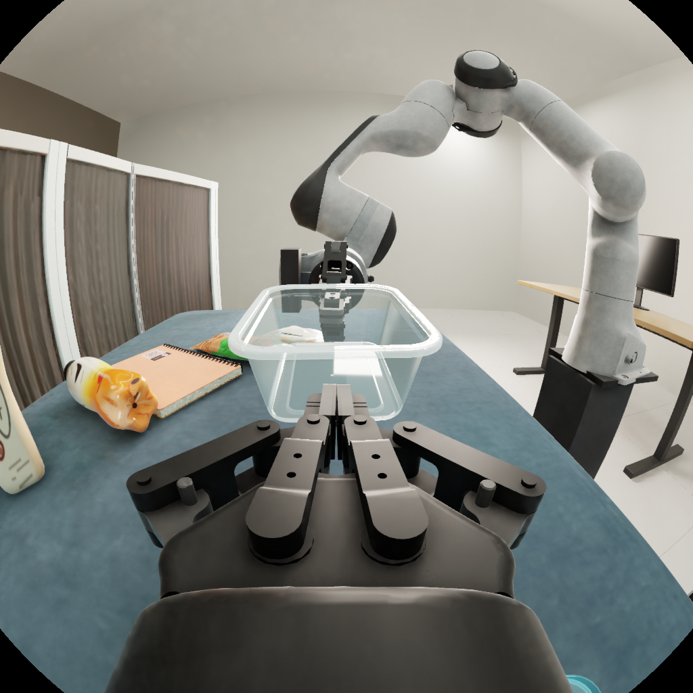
The point at (x=585, y=461) and the orange white drink bottle at (x=126, y=393) are 753 mm apart.
The real-world distance between the point at (x=227, y=445) and the clear plastic container at (x=318, y=321) is approximately 188 mm.
The distance of the point at (x=350, y=432) from the point at (x=122, y=301) is about 747 mm.
